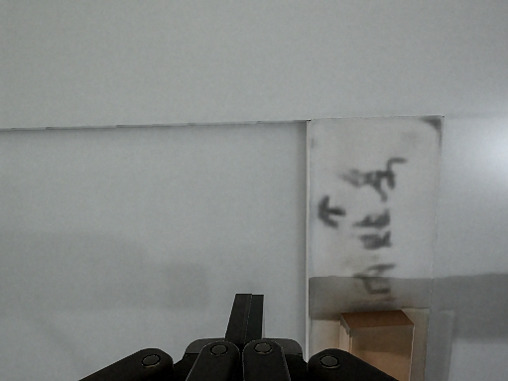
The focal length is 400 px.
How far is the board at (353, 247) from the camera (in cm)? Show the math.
True span ≈ 5.9 cm
Endpoints: (306, 247), (434, 248)
Span in the image = √((434 - 306)² + (248 - 247)²) = 128 px
Depth = focal length · true span / span in the image = 400 · 5.9 / 128 = 18.4 cm
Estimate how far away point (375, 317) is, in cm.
18.0
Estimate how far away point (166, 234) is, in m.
0.175
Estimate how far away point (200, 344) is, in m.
0.127
